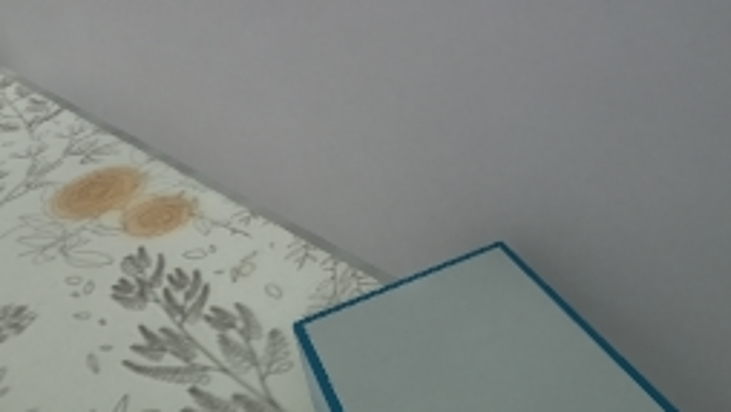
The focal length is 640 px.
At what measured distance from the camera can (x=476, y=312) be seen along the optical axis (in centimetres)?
14.6

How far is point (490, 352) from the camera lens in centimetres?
13.6

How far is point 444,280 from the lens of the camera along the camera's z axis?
6.14 inches

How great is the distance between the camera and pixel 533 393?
0.13 metres

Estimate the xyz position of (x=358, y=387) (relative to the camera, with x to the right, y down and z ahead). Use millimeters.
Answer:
(-1, 37, 133)

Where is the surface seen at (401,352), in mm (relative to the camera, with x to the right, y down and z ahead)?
(8, 31, 139)

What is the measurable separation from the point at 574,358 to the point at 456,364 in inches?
0.93

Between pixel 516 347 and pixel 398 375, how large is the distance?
0.03 meters

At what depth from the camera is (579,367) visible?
0.13 meters

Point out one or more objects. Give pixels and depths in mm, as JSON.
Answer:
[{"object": "blue grey block", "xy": [510, 401], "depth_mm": 126}]

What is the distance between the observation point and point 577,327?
5.48 inches

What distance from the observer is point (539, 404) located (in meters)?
0.12

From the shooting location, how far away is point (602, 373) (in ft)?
0.42
